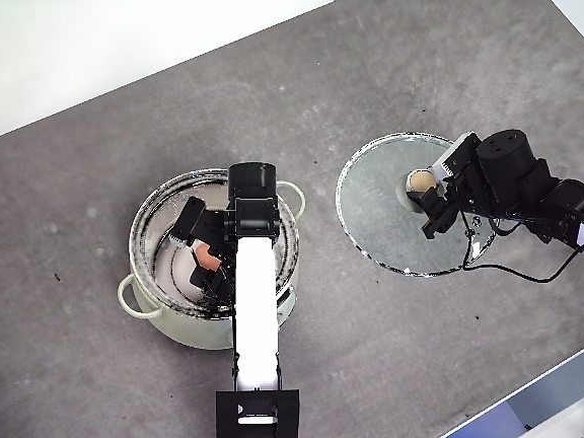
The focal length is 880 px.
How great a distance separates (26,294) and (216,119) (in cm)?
42.5

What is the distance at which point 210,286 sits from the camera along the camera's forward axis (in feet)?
3.692

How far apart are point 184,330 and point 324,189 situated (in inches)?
14.29

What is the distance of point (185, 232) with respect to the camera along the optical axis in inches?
44.53

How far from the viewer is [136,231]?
1.241 m

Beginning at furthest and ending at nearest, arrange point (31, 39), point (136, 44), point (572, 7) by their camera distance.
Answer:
point (572, 7)
point (136, 44)
point (31, 39)

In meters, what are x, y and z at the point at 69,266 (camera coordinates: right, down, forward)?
(-0.340, 0.072, 1.348)

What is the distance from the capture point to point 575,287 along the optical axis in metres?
1.391

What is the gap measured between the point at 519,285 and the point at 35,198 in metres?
0.779

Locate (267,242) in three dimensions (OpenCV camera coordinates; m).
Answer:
(-0.028, 0.027, 0.999)

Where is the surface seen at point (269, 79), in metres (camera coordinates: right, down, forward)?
(-0.040, -0.244, 1.536)

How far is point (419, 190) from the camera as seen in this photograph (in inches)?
47.20

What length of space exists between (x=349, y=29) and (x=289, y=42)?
11.5 centimetres

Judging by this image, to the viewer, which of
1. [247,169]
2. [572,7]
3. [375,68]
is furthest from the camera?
[572,7]

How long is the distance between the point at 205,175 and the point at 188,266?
0.450 ft

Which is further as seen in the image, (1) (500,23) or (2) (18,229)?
(1) (500,23)

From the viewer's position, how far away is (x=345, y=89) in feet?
5.045

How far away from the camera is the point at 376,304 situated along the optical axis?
1354mm

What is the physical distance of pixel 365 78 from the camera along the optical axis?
1552mm

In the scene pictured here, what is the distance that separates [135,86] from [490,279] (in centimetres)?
67.7

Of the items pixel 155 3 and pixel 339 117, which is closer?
pixel 155 3

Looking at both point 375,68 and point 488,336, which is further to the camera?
point 375,68

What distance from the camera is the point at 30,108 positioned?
1.436 m
